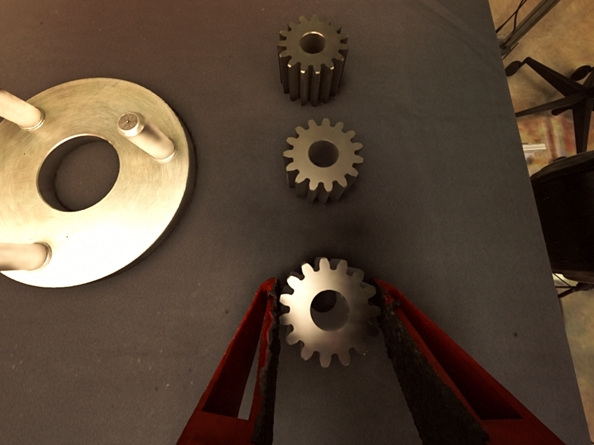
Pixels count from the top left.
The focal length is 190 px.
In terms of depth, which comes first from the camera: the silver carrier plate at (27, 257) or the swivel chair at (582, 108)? When the silver carrier plate at (27, 257) and the swivel chair at (582, 108) are compared by distance to the camera, the closer is the silver carrier plate.
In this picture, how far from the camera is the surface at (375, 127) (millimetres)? The camera sees the surface at (375, 127) at a depth of 129 millimeters.
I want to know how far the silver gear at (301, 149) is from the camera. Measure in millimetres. The silver gear at (301, 149) has a depth from the camera of 99 millimeters.
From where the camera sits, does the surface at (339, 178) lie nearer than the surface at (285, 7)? yes
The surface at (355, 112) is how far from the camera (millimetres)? From where the picture was taken, the surface at (355, 112) is about 131 millimeters away.
